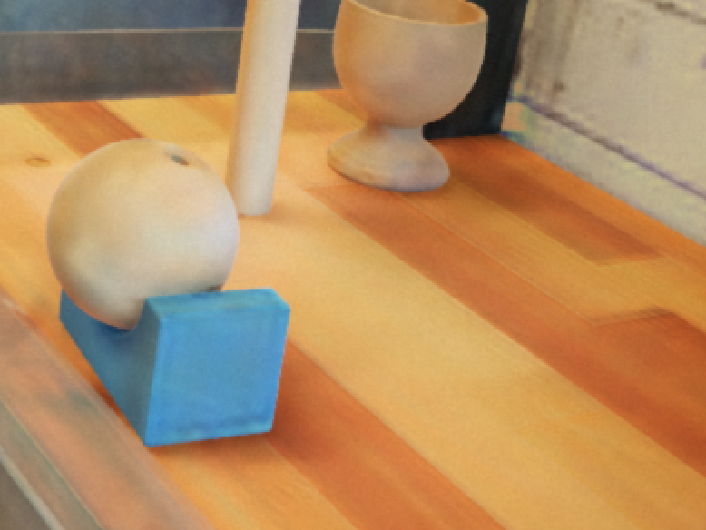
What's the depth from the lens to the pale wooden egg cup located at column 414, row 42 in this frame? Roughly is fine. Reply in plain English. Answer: The pale wooden egg cup located at column 414, row 42 has a depth from the camera of 46 cm.
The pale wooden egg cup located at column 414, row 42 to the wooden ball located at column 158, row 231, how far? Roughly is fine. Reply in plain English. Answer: Between the pale wooden egg cup located at column 414, row 42 and the wooden ball located at column 158, row 231, the distance is 17 cm.
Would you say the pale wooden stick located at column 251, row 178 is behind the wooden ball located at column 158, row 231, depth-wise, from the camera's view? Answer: yep
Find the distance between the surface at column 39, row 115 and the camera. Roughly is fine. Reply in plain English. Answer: The distance from the camera to the surface at column 39, row 115 comes out to 50 cm.
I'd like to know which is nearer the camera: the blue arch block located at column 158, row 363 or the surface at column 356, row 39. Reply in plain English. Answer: When the blue arch block located at column 158, row 363 and the surface at column 356, row 39 are compared by distance to the camera, the closer is the blue arch block located at column 158, row 363.
